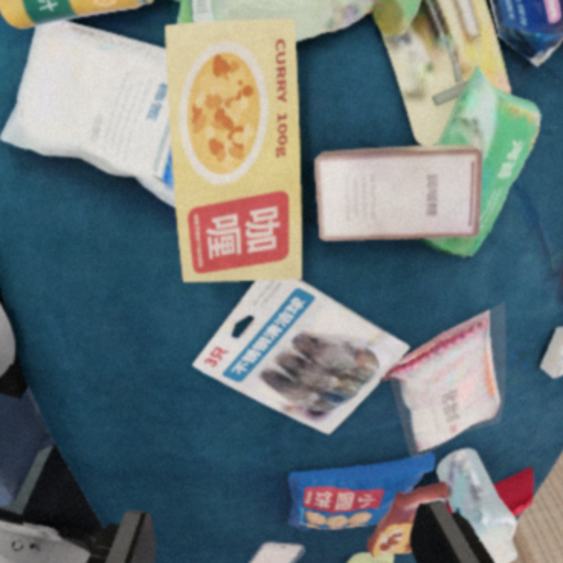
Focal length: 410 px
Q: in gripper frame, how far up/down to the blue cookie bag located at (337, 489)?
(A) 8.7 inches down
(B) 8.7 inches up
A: A
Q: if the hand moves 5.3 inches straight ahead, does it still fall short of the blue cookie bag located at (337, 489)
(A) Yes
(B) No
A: A
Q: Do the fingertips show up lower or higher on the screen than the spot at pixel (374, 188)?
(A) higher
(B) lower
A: B
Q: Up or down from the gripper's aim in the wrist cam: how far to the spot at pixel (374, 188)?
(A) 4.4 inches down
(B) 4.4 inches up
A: B
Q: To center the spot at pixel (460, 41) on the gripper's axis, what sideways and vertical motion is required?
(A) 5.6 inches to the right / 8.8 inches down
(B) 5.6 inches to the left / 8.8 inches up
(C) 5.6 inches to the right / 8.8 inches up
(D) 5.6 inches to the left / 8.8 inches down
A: C
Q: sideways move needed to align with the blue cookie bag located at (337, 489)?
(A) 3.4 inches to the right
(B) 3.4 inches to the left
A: A
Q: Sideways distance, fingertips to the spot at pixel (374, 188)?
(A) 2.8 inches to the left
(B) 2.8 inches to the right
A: B
